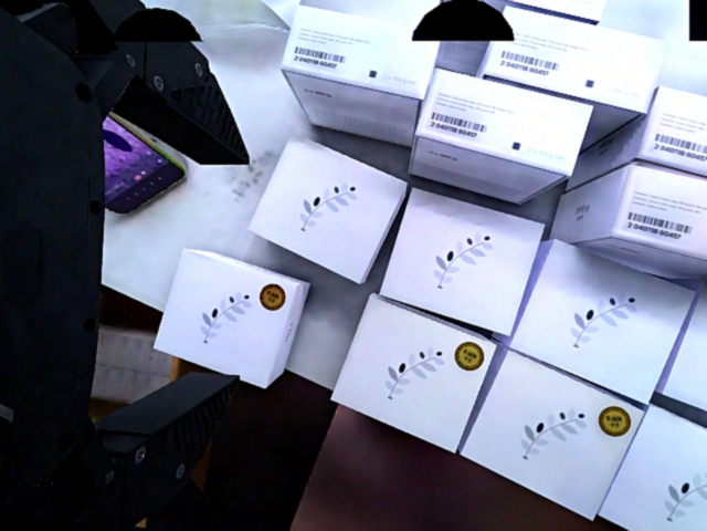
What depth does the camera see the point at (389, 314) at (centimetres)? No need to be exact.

27 cm.

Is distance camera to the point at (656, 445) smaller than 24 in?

Yes.

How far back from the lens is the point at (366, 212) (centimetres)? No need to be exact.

27 cm.

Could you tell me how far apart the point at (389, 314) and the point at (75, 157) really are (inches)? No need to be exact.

9 in.

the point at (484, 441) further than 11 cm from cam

Yes.

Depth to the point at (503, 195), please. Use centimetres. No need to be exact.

29 cm.

